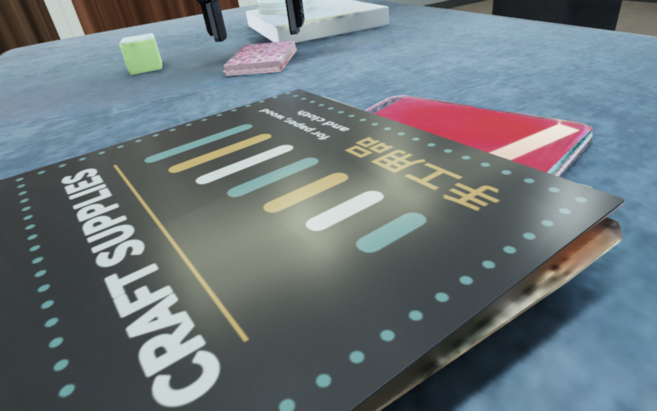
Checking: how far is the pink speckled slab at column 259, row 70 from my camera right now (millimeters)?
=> 425mm from the camera.
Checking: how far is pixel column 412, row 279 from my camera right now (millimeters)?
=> 114mm from the camera.
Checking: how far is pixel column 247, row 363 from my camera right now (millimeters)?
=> 97mm from the camera.
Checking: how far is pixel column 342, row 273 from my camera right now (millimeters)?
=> 119mm from the camera.
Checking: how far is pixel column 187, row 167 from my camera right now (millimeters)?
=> 189mm from the camera.
